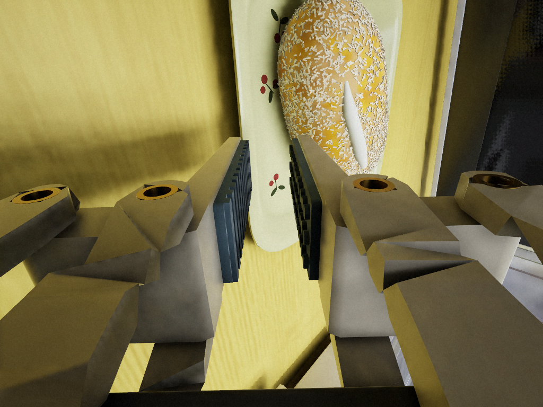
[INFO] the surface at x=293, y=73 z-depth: 0.131 m
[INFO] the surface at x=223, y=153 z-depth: 0.082 m
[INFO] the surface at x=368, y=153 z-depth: 0.155 m
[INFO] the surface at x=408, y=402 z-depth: 0.019 m
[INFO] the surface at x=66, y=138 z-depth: 0.092 m
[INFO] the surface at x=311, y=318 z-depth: 0.267 m
